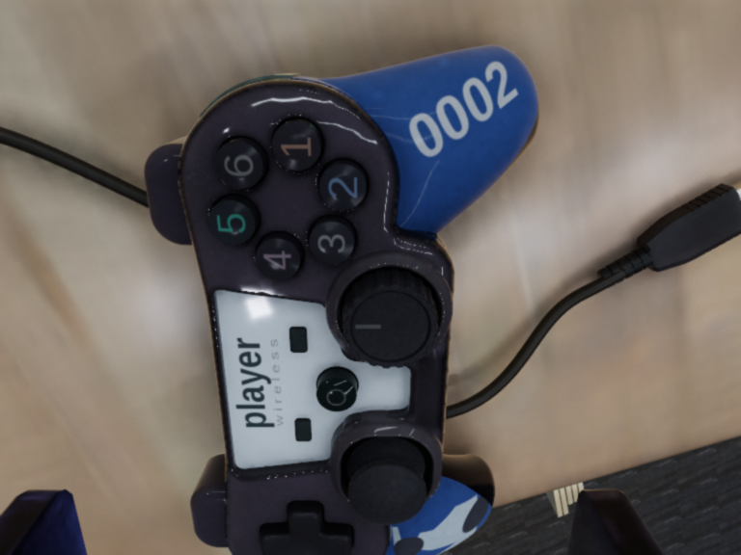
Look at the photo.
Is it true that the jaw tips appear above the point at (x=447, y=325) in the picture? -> no
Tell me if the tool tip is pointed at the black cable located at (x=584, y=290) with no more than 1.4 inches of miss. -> no
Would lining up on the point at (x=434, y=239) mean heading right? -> yes
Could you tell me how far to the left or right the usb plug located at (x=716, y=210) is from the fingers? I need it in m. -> right 0.110 metres
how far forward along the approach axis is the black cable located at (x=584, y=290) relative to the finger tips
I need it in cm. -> 6.9 centimetres
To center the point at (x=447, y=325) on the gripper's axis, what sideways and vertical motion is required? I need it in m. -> right 0.025 metres, then up 0.020 metres
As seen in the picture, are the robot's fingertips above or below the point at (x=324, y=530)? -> above
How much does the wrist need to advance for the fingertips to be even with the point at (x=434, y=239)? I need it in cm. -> 2.9 centimetres
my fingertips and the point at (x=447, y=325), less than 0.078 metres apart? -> yes
